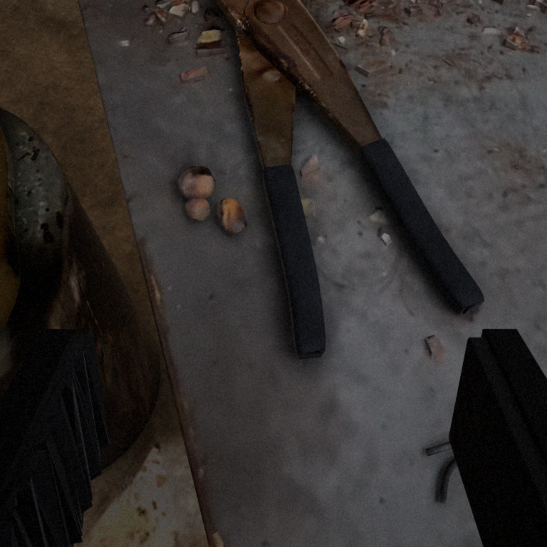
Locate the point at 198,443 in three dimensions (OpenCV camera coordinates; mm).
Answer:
(-26, 60, 224)

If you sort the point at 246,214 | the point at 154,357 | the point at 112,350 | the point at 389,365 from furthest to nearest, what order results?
the point at 154,357
the point at 112,350
the point at 246,214
the point at 389,365

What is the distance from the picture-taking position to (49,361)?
11.3cm

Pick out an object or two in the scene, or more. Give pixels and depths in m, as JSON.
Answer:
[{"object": "pliers", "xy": [296, 50], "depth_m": 0.277}, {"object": "bent dark wire", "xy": [443, 499], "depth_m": 0.213}]

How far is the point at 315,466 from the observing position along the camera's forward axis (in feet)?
0.72

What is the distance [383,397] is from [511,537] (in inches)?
5.18

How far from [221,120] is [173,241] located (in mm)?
61

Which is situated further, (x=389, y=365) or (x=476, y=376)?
(x=389, y=365)

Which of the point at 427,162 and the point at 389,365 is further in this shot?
the point at 427,162

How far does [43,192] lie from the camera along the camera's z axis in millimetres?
630

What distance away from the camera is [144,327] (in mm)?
1019

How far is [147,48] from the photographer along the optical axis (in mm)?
296

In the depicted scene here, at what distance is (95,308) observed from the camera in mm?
716

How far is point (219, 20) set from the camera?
0.30m

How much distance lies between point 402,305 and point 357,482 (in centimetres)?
6.8

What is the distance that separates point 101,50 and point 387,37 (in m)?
0.13

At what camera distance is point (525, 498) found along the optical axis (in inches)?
3.68

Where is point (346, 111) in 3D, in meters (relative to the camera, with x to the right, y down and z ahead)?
(0.031, -0.068, 0.267)
